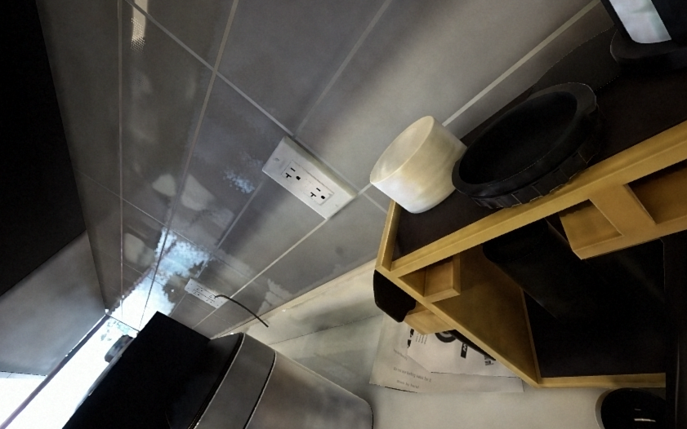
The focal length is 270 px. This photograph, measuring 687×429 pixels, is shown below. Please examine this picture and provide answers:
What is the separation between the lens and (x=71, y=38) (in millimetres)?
307

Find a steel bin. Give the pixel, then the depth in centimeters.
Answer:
[238,391], 28.3 centimeters

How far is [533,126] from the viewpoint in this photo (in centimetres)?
16.1

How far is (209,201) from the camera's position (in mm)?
446

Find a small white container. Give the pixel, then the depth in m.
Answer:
(428, 159), 0.181 m

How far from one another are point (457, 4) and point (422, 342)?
1.224 ft

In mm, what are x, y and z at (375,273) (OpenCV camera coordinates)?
(27, 52, 233)

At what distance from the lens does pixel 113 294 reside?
43.51 inches

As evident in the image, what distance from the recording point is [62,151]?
433 millimetres

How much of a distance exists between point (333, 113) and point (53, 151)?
47.2cm

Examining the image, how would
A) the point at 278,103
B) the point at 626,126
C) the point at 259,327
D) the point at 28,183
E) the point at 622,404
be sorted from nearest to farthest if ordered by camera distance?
the point at 626,126 < the point at 622,404 < the point at 278,103 < the point at 28,183 < the point at 259,327

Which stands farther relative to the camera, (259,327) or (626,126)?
(259,327)

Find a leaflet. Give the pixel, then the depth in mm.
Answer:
(386,368), 400 mm

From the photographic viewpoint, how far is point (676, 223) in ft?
0.392

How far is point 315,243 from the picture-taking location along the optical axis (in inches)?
17.36

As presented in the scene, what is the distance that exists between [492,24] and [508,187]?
14.4 cm

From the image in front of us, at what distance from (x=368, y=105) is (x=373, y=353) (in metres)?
0.381

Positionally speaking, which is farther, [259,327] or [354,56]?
[259,327]

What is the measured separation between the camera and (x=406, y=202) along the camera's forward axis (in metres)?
0.204

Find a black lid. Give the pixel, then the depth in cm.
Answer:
(572,133), 11.6 cm

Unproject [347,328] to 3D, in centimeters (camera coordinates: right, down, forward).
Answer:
(0.7, 23.7, 55.5)
